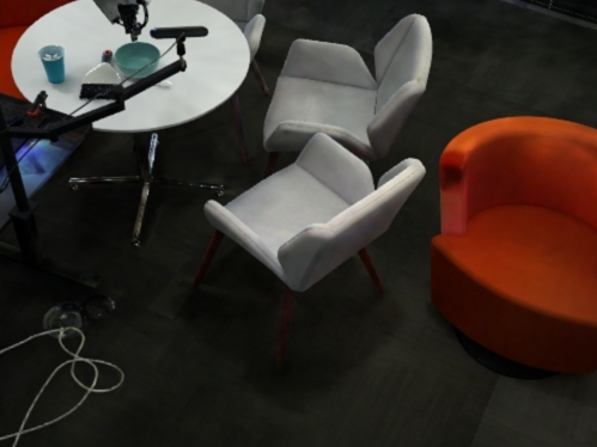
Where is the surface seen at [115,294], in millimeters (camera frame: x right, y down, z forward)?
(-746, 290, 3376)

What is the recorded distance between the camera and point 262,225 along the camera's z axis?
3.045 m

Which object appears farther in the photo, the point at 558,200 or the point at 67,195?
the point at 67,195

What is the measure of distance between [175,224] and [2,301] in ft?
2.579

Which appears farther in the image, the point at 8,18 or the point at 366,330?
the point at 8,18

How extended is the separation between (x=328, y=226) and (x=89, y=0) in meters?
1.644

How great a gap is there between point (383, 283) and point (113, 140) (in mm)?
1516

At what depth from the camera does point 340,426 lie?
3005mm

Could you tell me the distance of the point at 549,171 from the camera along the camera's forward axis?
3142 mm

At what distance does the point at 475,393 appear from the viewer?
3126 mm

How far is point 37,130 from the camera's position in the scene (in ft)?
7.617

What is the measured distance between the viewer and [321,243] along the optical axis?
2.580 metres

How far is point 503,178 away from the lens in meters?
3.153

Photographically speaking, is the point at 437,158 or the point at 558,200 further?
the point at 437,158

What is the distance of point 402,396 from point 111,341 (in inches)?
44.98

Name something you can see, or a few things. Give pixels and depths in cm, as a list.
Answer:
- blue cup [52, 69]: 304.9 cm
- grey chair [322, 212]: 311.4 cm

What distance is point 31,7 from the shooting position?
384.6 cm

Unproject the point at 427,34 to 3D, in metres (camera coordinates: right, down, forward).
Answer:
(0.510, -0.747, 3.267)
